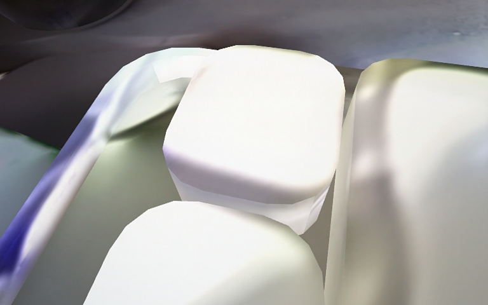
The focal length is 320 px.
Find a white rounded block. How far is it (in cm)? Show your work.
Pixel: (280, 120)
Opposite edges: (177, 107), (339, 154)
Size in pixels = sqrt((339 - 177)**2 + (154 - 107)**2) = 169 px
Physical size ~ 6.0 cm
Distance = focal length * physical size / size in pixels = 320 * 6.0 / 169 = 11.4 cm
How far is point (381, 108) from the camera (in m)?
0.117
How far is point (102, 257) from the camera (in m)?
0.122
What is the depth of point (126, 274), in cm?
8.7
